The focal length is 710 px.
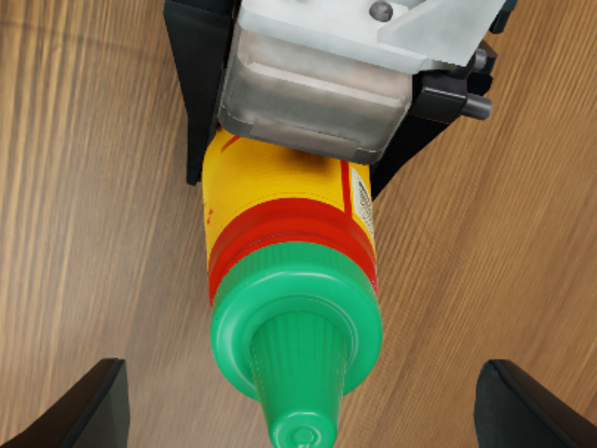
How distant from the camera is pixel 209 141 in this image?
249mm

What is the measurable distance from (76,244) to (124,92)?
7.7cm

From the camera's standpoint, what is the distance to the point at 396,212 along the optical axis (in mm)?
324

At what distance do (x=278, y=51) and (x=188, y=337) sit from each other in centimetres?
22.1

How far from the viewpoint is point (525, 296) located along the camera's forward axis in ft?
1.137

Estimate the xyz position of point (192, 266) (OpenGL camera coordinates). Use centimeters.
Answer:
(-5.0, -2.0, -33.2)

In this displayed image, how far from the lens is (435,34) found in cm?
15.4

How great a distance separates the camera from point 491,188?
0.321 m

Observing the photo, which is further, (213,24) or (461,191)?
(461,191)

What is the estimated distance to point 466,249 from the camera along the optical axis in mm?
334

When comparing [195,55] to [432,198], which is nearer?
[195,55]

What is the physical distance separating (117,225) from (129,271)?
2.4 cm

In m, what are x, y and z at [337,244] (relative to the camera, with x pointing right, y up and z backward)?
(0.009, -0.005, -0.174)

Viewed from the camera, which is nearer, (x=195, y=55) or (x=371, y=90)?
(x=371, y=90)

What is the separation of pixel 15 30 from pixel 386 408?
25.2 centimetres

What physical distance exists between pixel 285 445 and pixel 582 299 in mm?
250

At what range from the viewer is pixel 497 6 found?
0.481ft

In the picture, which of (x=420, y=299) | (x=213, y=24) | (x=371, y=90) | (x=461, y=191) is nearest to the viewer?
(x=371, y=90)

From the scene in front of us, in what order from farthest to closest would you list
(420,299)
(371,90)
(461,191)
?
1. (420,299)
2. (461,191)
3. (371,90)

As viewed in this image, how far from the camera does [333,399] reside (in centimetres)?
14.4

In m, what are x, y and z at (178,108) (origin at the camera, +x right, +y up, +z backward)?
(-0.051, 0.049, -0.299)

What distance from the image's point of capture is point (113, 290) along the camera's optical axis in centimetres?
33.6
